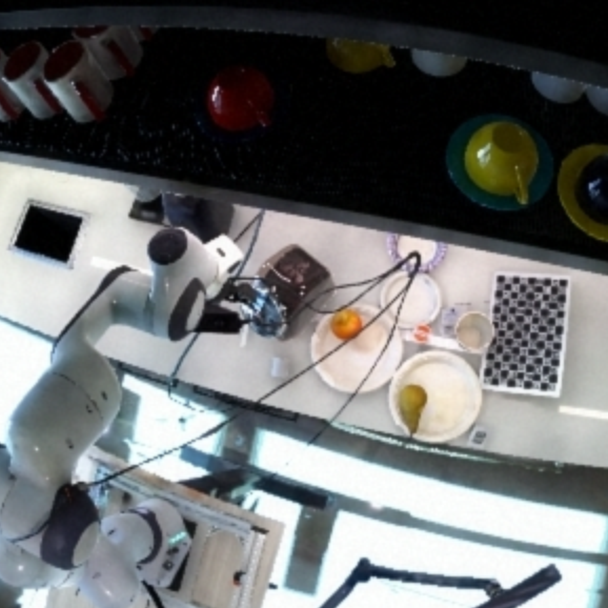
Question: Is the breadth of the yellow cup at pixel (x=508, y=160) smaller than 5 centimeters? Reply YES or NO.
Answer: NO

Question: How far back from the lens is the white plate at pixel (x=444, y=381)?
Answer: Relative to the camera, the white plate at pixel (x=444, y=381) sits at a depth of 121.2 centimeters.

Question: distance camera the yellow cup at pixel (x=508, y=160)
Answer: The image puts the yellow cup at pixel (x=508, y=160) at a depth of 59.6 centimeters.

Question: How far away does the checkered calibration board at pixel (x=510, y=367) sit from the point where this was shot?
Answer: The camera sees the checkered calibration board at pixel (x=510, y=367) at a depth of 119.0 centimeters.

